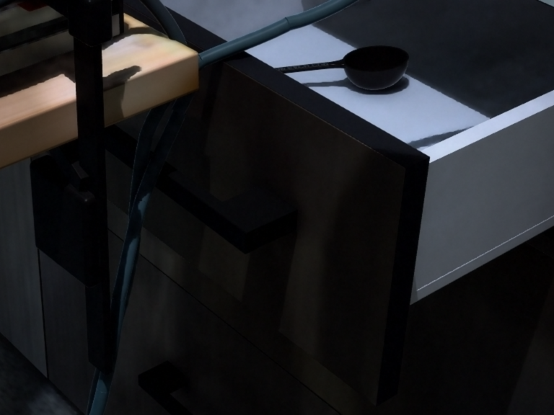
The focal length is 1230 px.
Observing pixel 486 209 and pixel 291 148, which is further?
pixel 486 209

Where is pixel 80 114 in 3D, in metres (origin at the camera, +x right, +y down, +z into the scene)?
(-0.103, -0.049, 0.641)

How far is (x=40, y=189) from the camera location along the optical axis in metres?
0.688

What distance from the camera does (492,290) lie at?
91.5 cm

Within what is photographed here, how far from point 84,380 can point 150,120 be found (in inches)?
34.91

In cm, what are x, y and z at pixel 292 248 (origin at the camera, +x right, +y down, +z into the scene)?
(0.9, 2.4, 72.6)

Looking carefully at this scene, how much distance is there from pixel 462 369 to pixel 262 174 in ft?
1.073

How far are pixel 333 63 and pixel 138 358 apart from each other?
1.942 feet

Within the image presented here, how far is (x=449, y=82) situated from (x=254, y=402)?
437mm

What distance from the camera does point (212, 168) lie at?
2.503 feet

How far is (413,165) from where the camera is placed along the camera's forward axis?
630 millimetres

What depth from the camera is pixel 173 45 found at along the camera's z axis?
0.695 m

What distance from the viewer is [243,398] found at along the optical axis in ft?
4.112

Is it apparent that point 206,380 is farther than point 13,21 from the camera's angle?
Yes

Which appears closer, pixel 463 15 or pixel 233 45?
pixel 233 45

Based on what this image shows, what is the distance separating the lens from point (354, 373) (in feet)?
2.370

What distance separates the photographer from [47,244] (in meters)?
0.706
